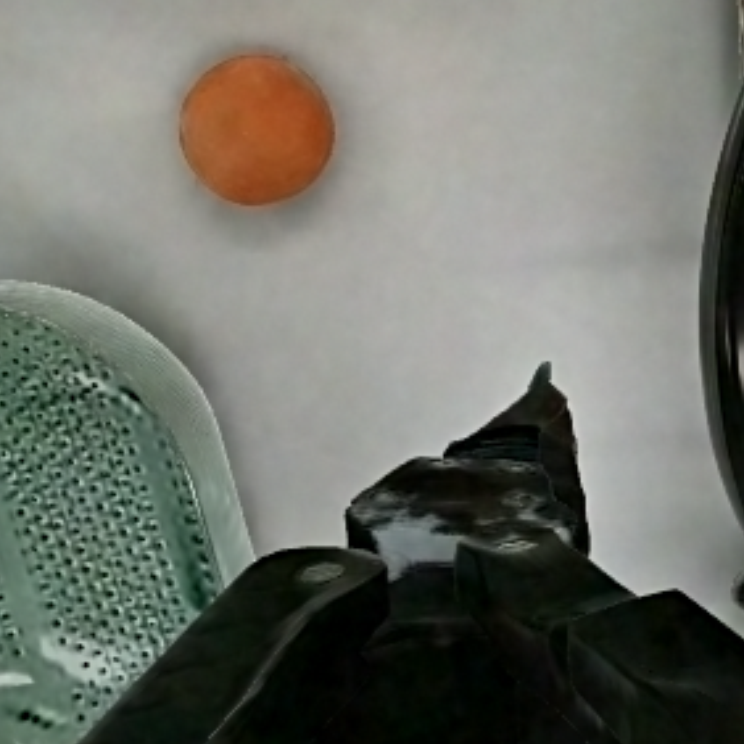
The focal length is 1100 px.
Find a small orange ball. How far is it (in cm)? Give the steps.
Position in the image: (228, 114)
Edge pixels: (180, 130), (334, 130)
Size in the image = 334 - 180 = 154 px
True size ≈ 5.8 cm
Depth = focal length · true size / size in the image = 1100 · 5.8 / 154 = 41.4 cm
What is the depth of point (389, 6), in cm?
44.3
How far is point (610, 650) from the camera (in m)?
0.081
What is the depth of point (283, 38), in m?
0.446
